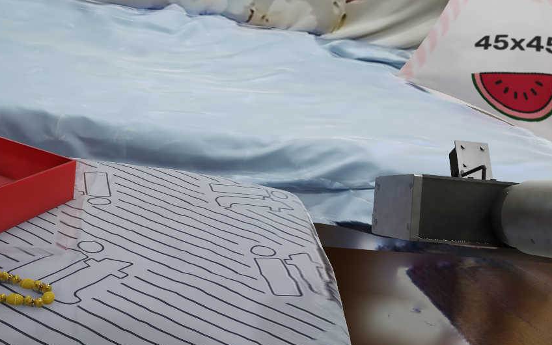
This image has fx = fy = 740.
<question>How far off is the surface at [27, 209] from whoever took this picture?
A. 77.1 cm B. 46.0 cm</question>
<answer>A. 77.1 cm</answer>
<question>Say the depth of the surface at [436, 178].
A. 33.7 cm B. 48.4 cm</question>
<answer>B. 48.4 cm</answer>
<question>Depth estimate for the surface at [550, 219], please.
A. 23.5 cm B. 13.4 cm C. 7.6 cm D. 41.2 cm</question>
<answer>D. 41.2 cm</answer>
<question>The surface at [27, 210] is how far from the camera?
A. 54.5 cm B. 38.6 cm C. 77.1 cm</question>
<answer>C. 77.1 cm</answer>
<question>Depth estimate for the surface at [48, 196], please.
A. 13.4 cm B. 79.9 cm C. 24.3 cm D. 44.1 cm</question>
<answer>B. 79.9 cm</answer>
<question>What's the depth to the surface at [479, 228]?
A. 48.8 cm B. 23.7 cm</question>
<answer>A. 48.8 cm</answer>
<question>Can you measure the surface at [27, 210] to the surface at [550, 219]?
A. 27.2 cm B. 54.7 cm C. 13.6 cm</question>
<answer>B. 54.7 cm</answer>
